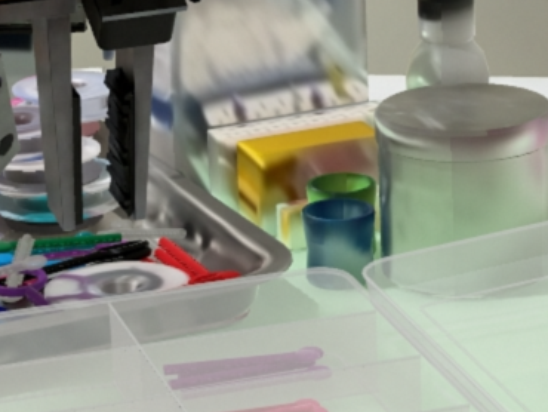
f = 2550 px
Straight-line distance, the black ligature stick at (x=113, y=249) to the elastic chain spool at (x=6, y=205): 8.3 centimetres.
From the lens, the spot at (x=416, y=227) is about 108.1 centimetres away.
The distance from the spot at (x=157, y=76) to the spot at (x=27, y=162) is 7.7 centimetres.
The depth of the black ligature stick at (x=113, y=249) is 112.1 centimetres.
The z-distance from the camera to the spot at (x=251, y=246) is 108.9 centimetres.
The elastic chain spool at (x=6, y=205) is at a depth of 118.2 centimetres.
